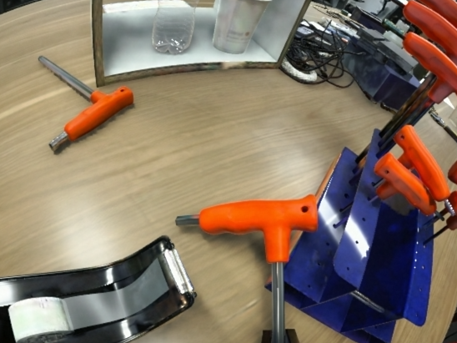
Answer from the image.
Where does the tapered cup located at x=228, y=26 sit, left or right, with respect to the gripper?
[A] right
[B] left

[B]

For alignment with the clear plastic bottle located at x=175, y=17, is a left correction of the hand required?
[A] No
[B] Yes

[B]

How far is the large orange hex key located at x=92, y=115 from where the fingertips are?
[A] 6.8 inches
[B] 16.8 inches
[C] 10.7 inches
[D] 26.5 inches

[C]

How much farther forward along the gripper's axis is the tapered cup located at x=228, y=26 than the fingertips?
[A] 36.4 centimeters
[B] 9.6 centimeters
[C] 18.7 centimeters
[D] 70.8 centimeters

[C]

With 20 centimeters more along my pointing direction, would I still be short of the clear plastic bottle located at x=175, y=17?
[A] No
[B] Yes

[A]

